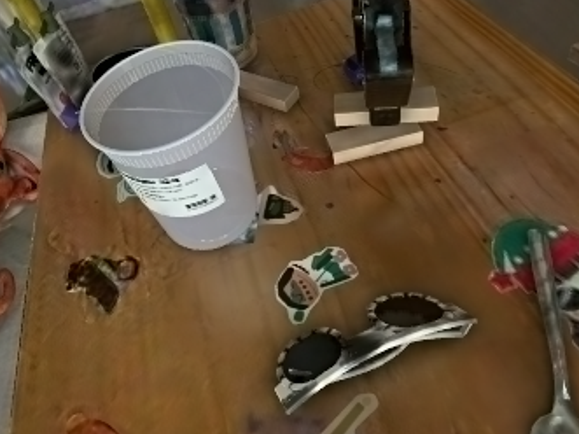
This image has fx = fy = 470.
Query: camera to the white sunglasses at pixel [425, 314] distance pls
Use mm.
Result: 333 millimeters
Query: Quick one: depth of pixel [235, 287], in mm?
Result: 378 millimeters
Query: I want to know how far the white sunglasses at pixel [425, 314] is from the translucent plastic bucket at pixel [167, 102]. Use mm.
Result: 238 millimeters
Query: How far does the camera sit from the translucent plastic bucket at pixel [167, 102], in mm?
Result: 376 millimeters
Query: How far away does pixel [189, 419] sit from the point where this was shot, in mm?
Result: 332 millimeters
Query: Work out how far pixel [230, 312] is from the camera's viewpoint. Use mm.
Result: 368 millimeters
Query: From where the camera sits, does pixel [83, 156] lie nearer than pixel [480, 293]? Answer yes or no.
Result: no
